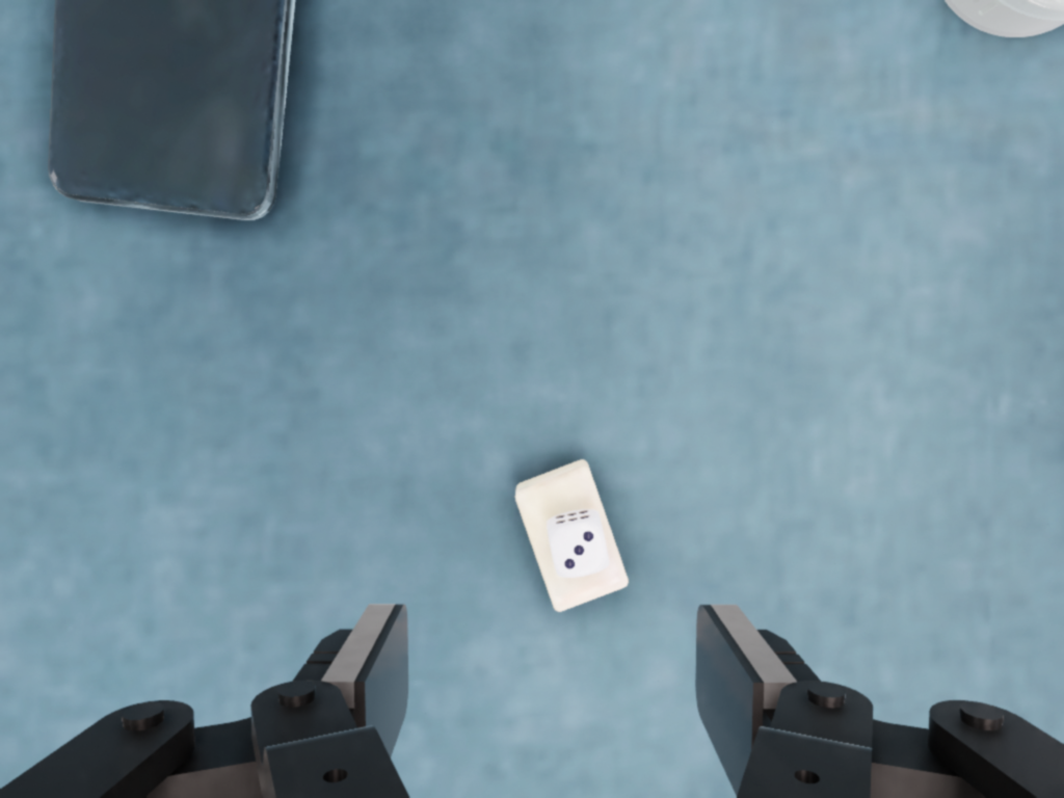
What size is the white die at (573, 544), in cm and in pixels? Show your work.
True size ≈ 1.7 cm
Opposite edges: (550, 549), (604, 538)
Apparent size = √((604 - 550)² + (549 - 538)²) = 55 px
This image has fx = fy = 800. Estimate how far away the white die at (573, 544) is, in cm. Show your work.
Distance = focal length × true size / apparent size = 800 × 1.7 / 55 = 24.7 cm
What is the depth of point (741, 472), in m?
0.269
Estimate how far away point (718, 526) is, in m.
0.271
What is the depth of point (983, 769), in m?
0.095
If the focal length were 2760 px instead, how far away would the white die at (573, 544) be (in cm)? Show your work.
Distance = focal length × true size / apparent size = 2760 × 1.7 / 55 = 85.3 cm
